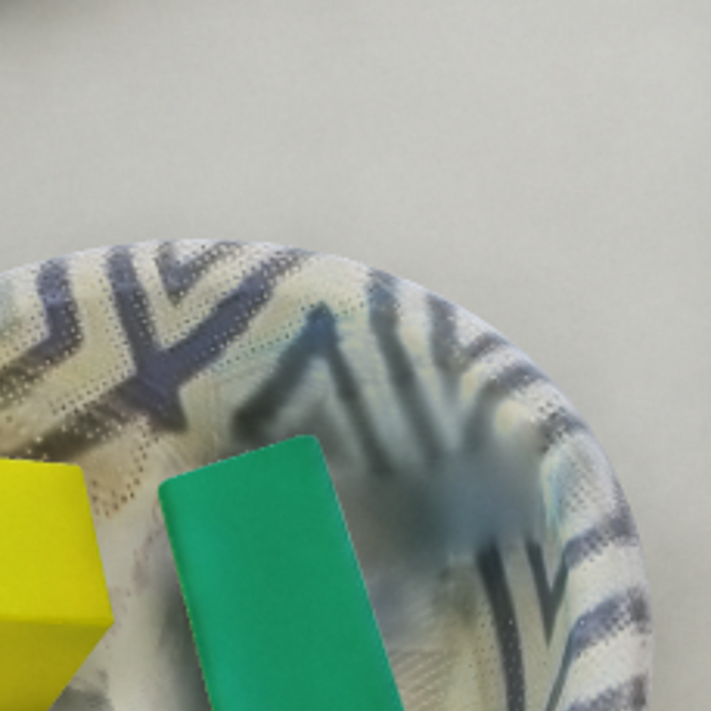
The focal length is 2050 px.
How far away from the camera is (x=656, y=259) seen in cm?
36.8

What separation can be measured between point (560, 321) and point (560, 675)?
9.0cm

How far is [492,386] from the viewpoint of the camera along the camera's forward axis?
31.0 cm

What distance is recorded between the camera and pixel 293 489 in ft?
1.038

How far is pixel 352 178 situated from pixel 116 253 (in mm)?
67

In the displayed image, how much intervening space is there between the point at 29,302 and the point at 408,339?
63 mm

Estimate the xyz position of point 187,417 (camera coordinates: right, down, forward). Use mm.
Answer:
(-28, 11, 349)

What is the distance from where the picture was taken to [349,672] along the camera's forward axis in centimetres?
29.6

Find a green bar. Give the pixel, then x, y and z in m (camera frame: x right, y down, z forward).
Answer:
[280, 606], at (-0.011, 0.037, 0.304)

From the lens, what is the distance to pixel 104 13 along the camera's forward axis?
42.8cm

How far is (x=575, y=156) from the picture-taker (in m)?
0.385

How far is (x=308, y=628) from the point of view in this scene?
301 millimetres

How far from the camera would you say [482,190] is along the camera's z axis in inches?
15.12

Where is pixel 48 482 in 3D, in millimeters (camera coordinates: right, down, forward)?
(-48, 20, 322)
